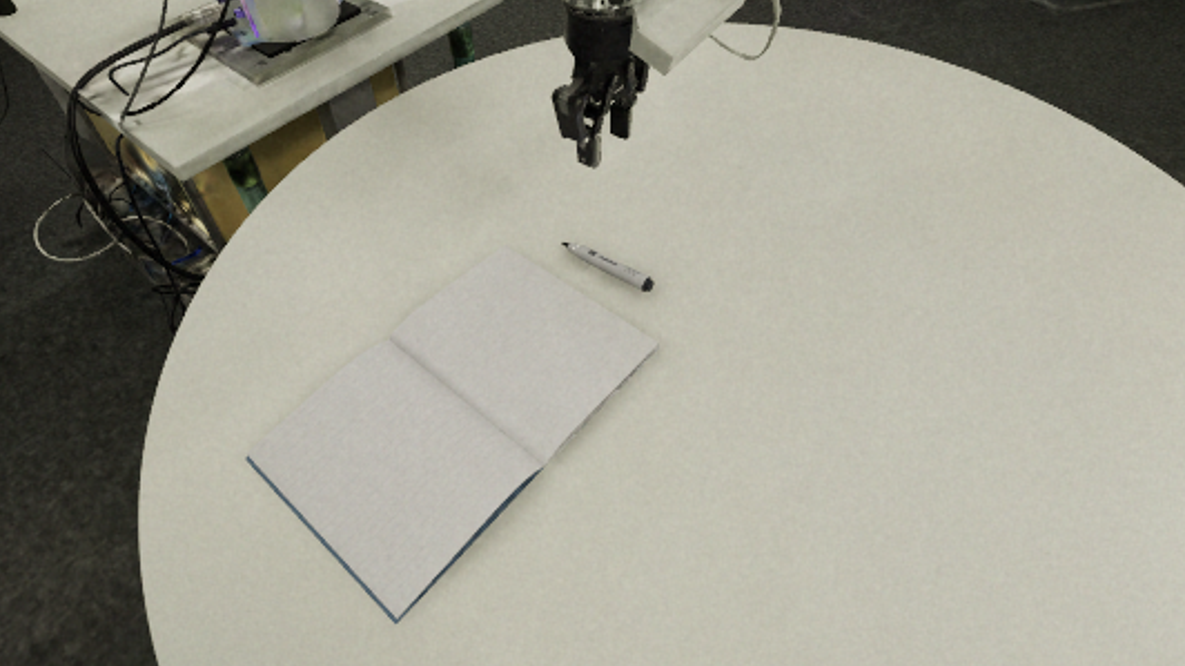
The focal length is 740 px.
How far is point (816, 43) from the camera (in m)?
1.137
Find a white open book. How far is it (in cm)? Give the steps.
Position in the image: (368, 486)
Endpoints: (318, 541), (572, 287)
Apparent size = √((572 − 318)² + (541 − 287)²) = 359 px
True size ≈ 35.1 cm
Distance = focal length × true size / apparent size = 740 × 35.1 / 359 = 72.4 cm
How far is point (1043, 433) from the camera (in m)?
0.678
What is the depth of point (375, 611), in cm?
59.8
